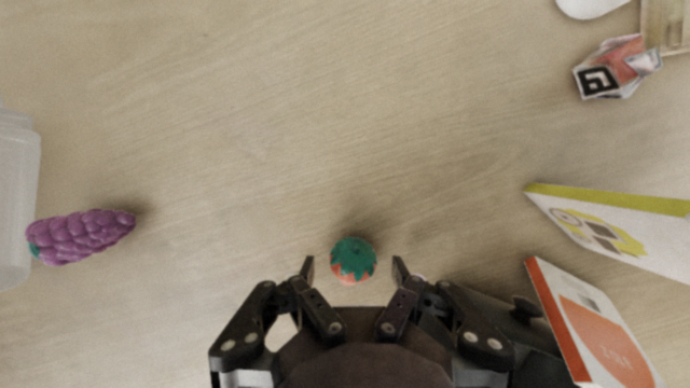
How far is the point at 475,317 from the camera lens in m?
0.11

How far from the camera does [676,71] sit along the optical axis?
190mm

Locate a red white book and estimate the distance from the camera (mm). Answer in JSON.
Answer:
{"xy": [618, 359], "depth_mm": 161}

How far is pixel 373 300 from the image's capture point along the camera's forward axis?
0.23 metres

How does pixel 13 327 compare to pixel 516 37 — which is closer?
pixel 516 37

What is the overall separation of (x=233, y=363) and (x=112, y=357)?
284 millimetres

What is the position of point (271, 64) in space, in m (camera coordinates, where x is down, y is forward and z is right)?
(-0.119, 0.189, -0.068)

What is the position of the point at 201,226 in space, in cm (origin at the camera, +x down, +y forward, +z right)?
(3.4, 21.3, -14.9)

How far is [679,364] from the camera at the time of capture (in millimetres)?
240

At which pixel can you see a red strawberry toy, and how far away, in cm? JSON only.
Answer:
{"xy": [346, 263], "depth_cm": 17.6}

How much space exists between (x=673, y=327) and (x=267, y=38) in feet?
1.73

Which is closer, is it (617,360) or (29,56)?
(617,360)

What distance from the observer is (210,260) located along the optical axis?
21.9 cm

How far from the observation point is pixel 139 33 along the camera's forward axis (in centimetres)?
18.5

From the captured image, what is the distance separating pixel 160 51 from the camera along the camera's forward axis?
187mm

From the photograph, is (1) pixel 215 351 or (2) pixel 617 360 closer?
(1) pixel 215 351

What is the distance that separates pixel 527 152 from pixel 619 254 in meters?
0.11

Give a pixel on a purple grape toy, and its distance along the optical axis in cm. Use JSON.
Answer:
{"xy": [91, 237], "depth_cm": 17.8}

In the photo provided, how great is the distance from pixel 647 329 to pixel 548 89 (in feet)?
0.97

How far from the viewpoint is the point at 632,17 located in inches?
7.22
